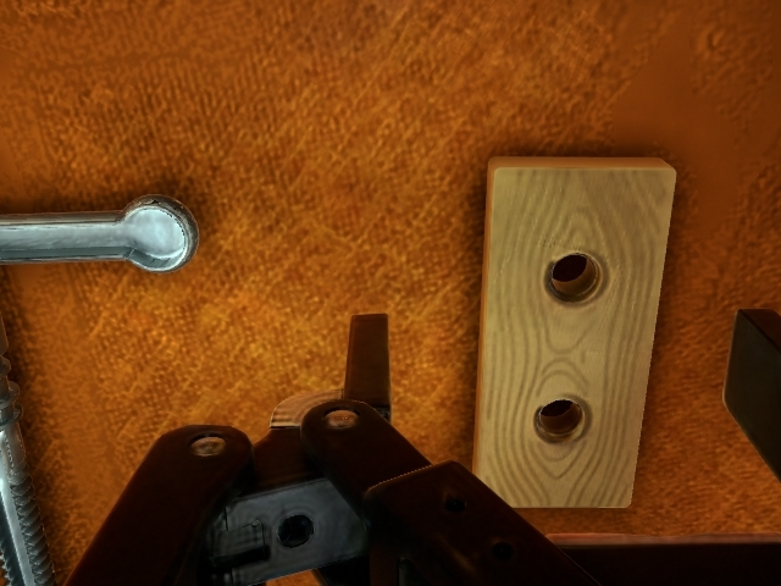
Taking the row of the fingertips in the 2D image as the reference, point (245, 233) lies above it.
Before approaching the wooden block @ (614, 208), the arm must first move 0.016 m right and 0.024 m up.
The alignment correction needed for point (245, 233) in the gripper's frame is 0.066 m left and 0.015 m up.
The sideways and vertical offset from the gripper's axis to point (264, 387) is 0.064 m left and 0.026 m down.
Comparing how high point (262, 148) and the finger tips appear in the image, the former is higher.
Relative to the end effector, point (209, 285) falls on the left.
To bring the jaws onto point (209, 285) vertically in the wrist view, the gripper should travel 0.002 m up.
